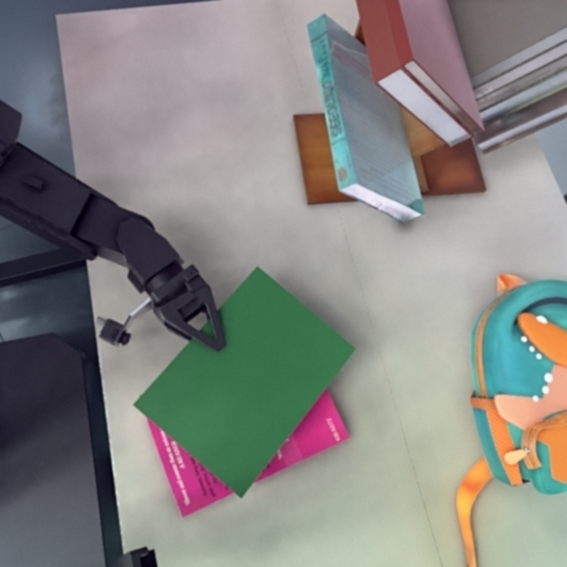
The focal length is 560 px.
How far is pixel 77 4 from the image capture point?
1945 millimetres

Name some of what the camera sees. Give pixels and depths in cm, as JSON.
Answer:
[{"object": "red book", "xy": [393, 78], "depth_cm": 48.8}, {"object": "teal book", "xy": [370, 141], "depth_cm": 70.9}, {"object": "green book", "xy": [255, 373], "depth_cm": 69.0}, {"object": "red-brown book", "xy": [439, 48], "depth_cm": 54.9}]

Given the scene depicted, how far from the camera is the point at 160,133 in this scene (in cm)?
91.7

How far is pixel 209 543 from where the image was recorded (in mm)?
711

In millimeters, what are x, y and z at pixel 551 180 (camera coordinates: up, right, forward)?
(178, 464, 962)

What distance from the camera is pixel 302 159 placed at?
91.5 centimetres

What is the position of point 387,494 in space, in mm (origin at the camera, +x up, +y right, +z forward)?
(-286, 142, 753)

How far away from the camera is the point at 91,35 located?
3.190ft

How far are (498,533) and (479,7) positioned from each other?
2.172 ft

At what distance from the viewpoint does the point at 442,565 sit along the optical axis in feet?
2.39

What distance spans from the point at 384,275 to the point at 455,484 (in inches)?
12.46

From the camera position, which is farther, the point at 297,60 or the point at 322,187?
the point at 297,60

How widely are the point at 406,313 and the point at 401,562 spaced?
34.3 cm

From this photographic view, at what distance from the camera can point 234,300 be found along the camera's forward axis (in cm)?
71.1

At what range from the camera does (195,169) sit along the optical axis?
89.9 cm

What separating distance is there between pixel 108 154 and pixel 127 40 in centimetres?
23.6

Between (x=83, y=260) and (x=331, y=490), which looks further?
(x=83, y=260)

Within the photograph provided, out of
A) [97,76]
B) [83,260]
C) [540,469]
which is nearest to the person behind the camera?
[540,469]
